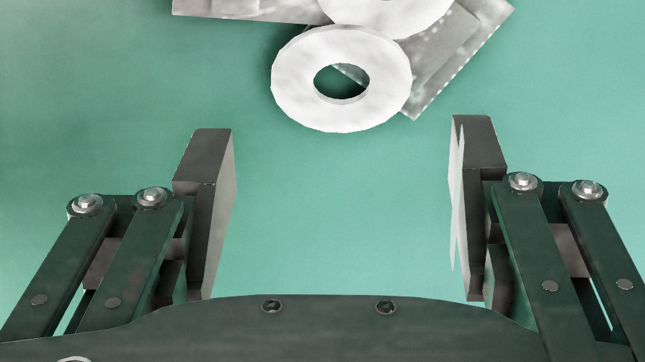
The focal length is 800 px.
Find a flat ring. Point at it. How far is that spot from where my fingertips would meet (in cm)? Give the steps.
Where the fingertips would meet: pixel (341, 161), depth: about 16.0 cm
Flat ring: pixel (318, 50), depth: about 18.4 cm
Forward = object depth - fingertip depth = 18.4 - 16.0 = 2.4 cm
Right of the fingertips: about -0.6 cm
Down from the fingertips: about -2.5 cm
Straight-line distance = sqrt(forward^2 + right^2 + down^2) = sqrt(2.4^2 + (-0.6)^2 + (-2.5)^2) = 3.5 cm
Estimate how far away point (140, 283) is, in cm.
11.4
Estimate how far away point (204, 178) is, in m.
0.143
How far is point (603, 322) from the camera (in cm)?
12.4
